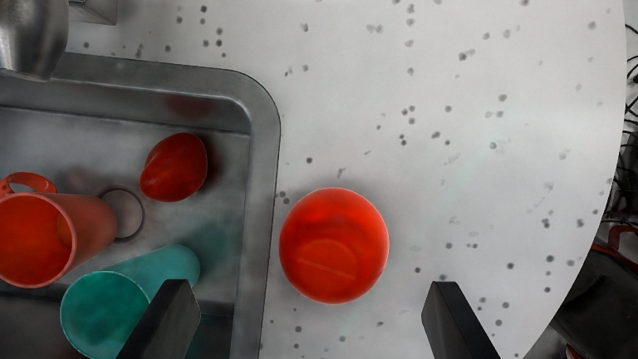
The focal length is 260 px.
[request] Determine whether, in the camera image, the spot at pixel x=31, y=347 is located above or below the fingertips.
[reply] below
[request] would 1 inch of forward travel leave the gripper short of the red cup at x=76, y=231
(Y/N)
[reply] Y
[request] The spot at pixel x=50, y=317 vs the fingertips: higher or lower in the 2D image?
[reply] lower
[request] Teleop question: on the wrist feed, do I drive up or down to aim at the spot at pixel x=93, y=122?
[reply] up
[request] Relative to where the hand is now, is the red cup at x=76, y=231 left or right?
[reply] left
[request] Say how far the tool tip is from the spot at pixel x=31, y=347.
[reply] around 7.6 inches
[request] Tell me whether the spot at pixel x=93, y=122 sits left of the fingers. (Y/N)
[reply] Y
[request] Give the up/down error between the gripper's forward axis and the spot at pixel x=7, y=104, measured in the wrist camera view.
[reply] 1.3 inches up
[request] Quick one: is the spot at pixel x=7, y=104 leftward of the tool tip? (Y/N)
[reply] Y
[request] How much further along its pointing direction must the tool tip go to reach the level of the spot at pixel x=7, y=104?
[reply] around 4.8 inches
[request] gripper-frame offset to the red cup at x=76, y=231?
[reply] 5.6 inches left, then 0.9 inches down, then 2.0 inches forward
